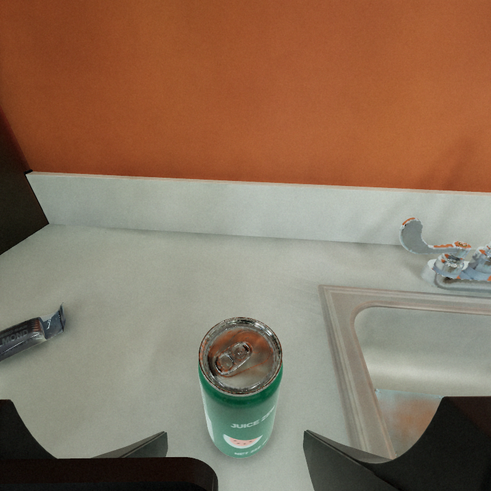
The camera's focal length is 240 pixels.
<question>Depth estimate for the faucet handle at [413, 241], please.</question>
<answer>32.0 cm</answer>
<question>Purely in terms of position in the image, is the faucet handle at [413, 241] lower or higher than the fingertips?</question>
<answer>Higher</answer>
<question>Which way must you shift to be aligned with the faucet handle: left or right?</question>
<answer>Right</answer>
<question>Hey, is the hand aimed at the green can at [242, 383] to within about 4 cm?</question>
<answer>Yes</answer>
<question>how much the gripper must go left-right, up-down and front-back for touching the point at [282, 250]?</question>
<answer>7.8 cm to the right, 2.7 cm up, 31.0 cm forward</answer>
